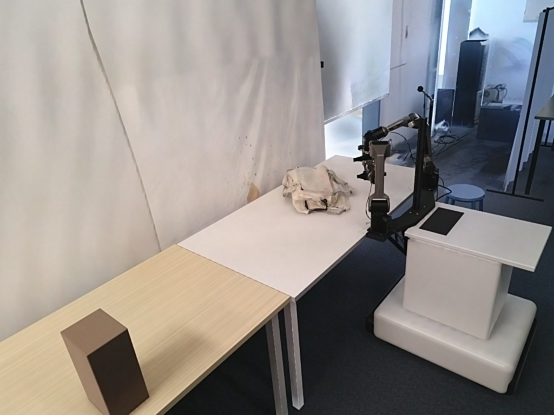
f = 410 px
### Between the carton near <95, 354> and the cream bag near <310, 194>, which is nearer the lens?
Looks like the carton.

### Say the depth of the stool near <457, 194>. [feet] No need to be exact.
Around 10 feet.

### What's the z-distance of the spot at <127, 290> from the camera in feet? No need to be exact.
Its depth is about 6 feet.

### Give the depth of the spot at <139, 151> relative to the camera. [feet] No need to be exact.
Estimated at 6 feet.

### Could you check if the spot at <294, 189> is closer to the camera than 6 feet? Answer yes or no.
No.

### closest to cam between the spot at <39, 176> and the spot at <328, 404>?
I'd say the spot at <39, 176>.

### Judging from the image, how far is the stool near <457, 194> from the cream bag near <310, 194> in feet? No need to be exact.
I'd say 5 feet.

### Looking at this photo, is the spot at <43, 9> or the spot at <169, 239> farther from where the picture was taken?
The spot at <169, 239>, I'd say.

